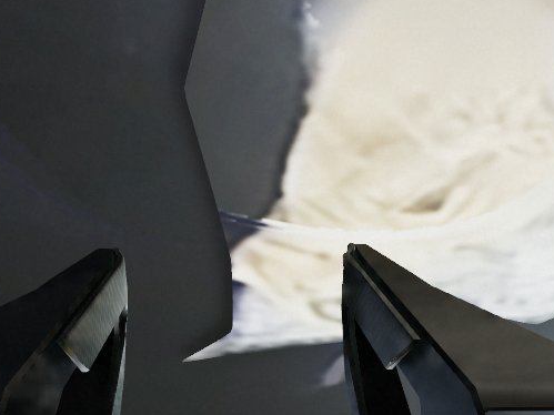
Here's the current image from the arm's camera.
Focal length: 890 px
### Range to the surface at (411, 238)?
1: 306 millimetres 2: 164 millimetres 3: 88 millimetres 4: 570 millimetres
1

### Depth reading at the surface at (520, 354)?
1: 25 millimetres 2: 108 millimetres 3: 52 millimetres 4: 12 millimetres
2

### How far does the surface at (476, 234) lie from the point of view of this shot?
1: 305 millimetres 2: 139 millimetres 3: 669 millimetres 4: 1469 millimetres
1

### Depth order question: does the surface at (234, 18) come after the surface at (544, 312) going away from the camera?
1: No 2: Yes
1

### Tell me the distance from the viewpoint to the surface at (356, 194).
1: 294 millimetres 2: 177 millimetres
1

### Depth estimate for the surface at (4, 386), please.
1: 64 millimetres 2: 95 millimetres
2

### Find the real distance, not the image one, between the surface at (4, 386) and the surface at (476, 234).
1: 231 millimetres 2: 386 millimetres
1

